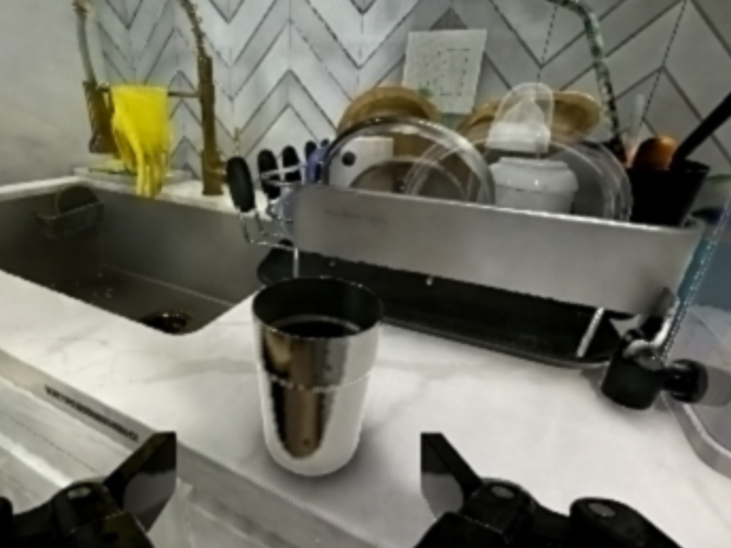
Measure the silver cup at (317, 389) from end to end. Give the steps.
True size ≈ 11.2 cm
Opposite edges: (317, 276), (317, 475)
Size in the image = 475 - 276 = 199 px
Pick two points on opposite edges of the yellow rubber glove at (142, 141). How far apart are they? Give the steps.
True size ≈ 9.9 cm
Opposite edges: (117, 144), (171, 139)
Size in the image = √((171 - 117)² + (144 - 139)²) = 54 px
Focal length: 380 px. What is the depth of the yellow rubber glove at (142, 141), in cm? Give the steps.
Depth = focal length · true size / size in the image = 380 · 9.9 / 54 = 69.7 cm
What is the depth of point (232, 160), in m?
0.389
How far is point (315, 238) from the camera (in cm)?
34.9
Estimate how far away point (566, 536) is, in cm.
8.3
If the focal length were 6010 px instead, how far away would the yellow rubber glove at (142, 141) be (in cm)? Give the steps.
Depth = focal length · true size / size in the image = 6010 · 9.9 / 54 = 1101.8 cm
